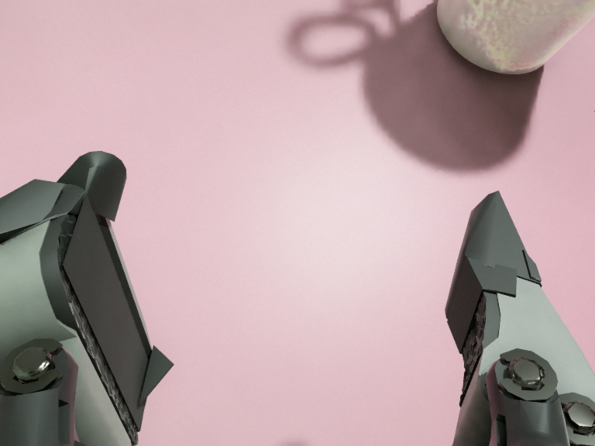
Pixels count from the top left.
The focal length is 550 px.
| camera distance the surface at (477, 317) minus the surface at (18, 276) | 1.0 inches |
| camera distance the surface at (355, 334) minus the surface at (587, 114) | -2.7 inches |
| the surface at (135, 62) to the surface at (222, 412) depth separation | 2.0 inches |
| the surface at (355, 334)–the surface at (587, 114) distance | 6.8 inches |
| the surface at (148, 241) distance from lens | 8.1 inches |
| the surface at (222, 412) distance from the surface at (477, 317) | 4.3 inches |
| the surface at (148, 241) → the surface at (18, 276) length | 4.9 inches |
